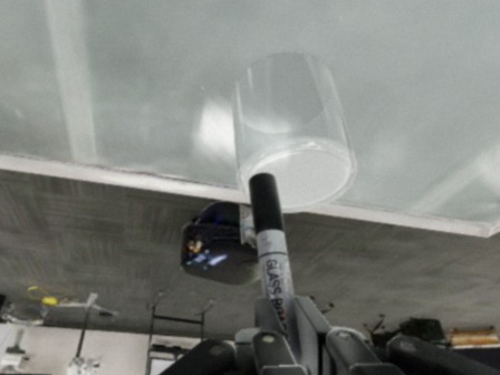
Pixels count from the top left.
[request] Determine the lateral and vertical displacement of the end effector required to align it with the clear cup seen at (303, 133) in the tool frame. Measure in cm.
[reply] Right 1.8 cm, up 9.2 cm
